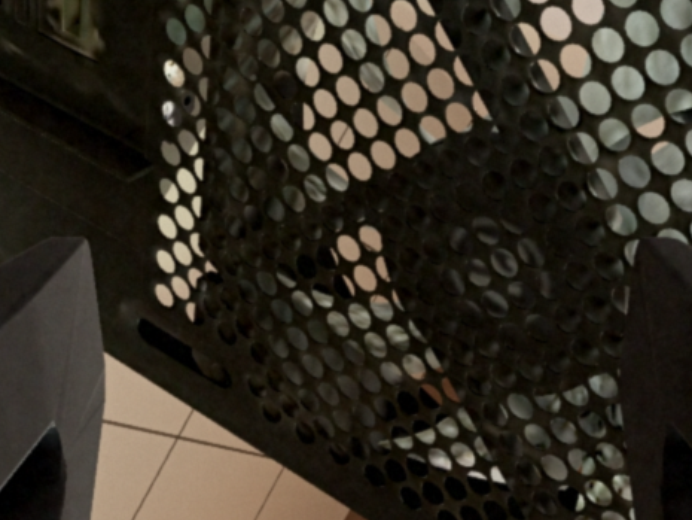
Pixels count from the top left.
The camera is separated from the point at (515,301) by 211 mm.
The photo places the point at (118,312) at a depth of 274 mm.
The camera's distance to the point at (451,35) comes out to 197 mm.
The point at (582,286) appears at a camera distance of 202 mm.
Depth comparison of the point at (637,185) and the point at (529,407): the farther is the point at (529,407).
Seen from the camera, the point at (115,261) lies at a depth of 268 mm.
